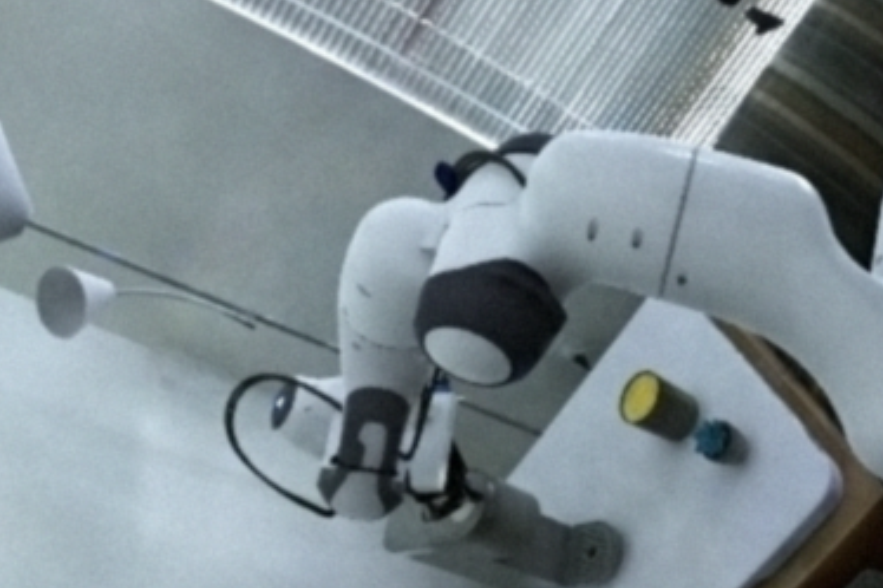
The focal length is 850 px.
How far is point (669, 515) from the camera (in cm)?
127.6
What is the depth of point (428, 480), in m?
1.039
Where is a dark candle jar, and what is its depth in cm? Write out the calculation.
Position in the image: (652, 397)
Edges: (623, 389), (695, 425)
Apparent size = sqrt((695 - 623)^2 + (425 - 389)^2) = 80 px
Physical size: about 13.0 cm
Depth = focal length * physical size / apparent size = 850 * 13.0 / 80 = 138.1 cm
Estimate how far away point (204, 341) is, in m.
1.890
